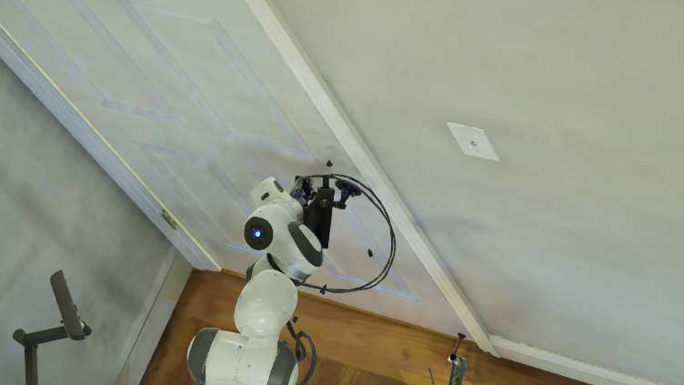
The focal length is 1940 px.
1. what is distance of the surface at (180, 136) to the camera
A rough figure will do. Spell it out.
Four hundred fifty-three centimetres.
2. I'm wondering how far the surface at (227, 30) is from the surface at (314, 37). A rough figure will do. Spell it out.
Twenty-two centimetres.
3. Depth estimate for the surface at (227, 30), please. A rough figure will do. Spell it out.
Three hundred eighty centimetres.
